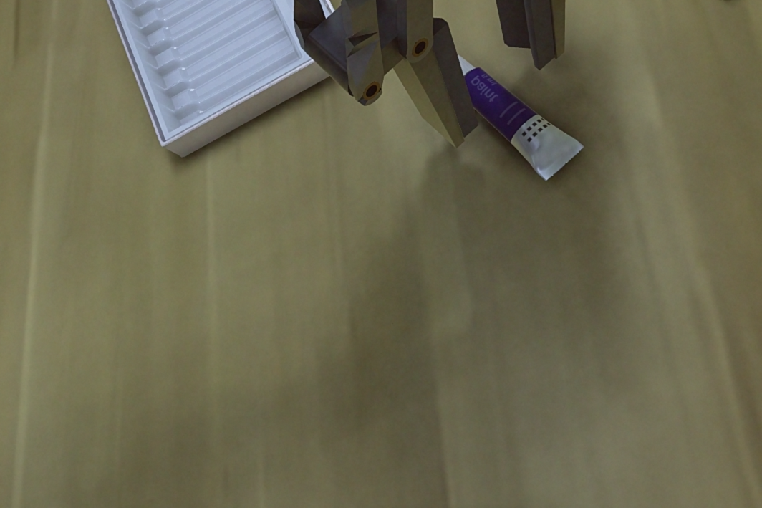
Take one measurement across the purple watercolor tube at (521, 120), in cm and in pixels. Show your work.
True size ≈ 5.2 cm
Endpoints: (471, 70), (564, 164)
Apparent size = √((564 − 471)² + (164 − 70)²) = 132 px
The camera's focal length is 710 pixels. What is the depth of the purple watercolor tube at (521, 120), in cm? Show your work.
Distance = focal length × true size / apparent size = 710 × 5.2 / 132 = 28.0 cm
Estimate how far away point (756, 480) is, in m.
0.224
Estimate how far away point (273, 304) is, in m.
0.290
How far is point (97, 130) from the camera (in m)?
0.346
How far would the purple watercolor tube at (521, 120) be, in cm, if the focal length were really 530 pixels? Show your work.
Distance = focal length × true size / apparent size = 530 × 5.2 / 132 = 20.9 cm
